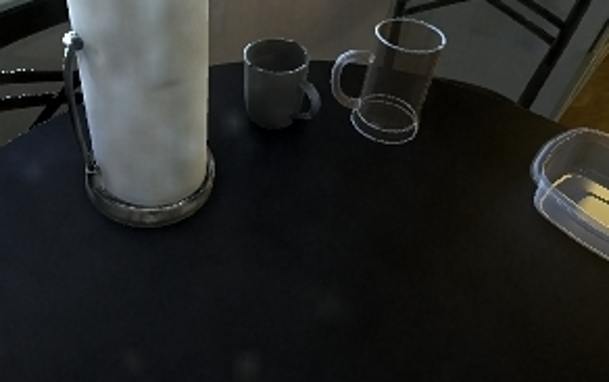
In camera coordinates, the chair at 17,19 has a depth of 60.4 centimetres.
Between the spot at 94,230 and the clear glass mug at 393,109, the more distant from the lens is the clear glass mug at 393,109.
The direct distance between the dark gray cup at 263,76 and the chair at 17,19 works out to 38.4 centimetres.
In this photo, of the spot at 345,82 and the metal paper towel holder at 163,211, the more distant one is the spot at 345,82.
The depth of the dark gray cup at 263,76 is 58.3 centimetres.
The distance between the lens and the white paper towel roll at 138,86 is 40.6 centimetres.
